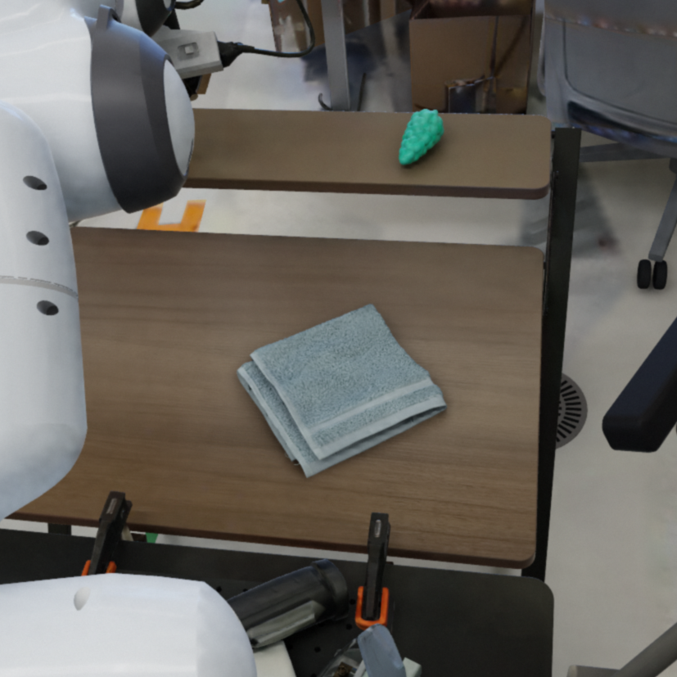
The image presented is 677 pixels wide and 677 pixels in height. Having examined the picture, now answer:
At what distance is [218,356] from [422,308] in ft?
0.817

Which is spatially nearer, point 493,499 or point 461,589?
point 461,589

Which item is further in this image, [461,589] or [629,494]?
[629,494]

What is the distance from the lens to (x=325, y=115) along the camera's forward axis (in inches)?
50.80

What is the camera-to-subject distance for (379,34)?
2.995m

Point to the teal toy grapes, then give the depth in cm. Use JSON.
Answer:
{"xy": [428, 124], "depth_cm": 119.7}

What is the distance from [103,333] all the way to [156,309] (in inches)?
2.79

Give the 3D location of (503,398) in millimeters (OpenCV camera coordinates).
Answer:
(179, 65, 1120)

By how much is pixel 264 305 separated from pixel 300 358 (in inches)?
4.62

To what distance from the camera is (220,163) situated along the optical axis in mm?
1234

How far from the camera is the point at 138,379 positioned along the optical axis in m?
1.178

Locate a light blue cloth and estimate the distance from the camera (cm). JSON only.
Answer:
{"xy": [343, 396], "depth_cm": 111.7}

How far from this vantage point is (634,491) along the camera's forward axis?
1.853 meters

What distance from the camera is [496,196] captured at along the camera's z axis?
1.171 metres

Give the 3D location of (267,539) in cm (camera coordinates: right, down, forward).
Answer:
(-7.1, 20.1, 102.2)

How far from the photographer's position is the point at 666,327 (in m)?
2.120

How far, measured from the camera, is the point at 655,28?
178.8 centimetres

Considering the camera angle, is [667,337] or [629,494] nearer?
[667,337]

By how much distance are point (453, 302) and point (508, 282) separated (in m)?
0.074
